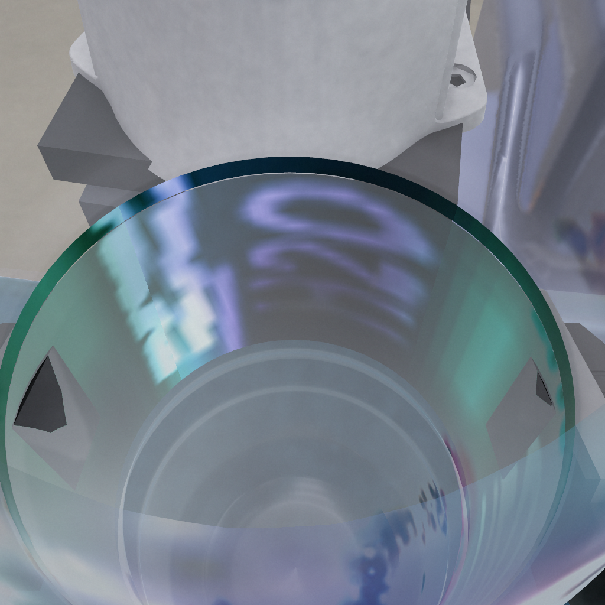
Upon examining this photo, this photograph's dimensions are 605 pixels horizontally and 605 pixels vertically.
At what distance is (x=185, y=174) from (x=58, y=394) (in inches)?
1.35

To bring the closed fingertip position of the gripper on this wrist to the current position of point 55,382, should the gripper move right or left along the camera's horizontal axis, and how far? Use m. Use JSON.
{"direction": "left", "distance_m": 0.031}

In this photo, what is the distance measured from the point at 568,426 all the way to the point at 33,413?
6.2 cm

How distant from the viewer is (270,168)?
89mm

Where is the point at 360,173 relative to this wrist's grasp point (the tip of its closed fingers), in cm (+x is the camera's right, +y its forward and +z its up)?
(1.0, -1.2, 2.4)

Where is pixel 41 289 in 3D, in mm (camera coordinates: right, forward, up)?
(-32, 76, 2)

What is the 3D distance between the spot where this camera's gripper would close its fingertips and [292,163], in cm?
2.8

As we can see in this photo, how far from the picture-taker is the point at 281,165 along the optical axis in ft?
0.292

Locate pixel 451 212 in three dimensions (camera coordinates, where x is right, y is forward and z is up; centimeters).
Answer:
(2.0, 8.4, 1.2)

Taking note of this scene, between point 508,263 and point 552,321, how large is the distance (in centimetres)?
1.0

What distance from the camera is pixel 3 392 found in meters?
0.070

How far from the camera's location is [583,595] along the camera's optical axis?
0.226ft

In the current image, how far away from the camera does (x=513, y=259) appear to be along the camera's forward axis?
0.078m

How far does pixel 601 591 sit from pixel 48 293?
0.071m

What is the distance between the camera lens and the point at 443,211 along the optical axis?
0.085m

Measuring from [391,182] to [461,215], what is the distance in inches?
0.43

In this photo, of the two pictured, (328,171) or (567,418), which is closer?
(567,418)

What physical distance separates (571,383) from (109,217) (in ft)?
0.197

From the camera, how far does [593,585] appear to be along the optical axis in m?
0.067

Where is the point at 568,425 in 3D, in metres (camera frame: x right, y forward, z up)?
(0.029, 0.068, -0.013)

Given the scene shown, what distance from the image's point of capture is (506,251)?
79 millimetres

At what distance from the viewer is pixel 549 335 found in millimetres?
74
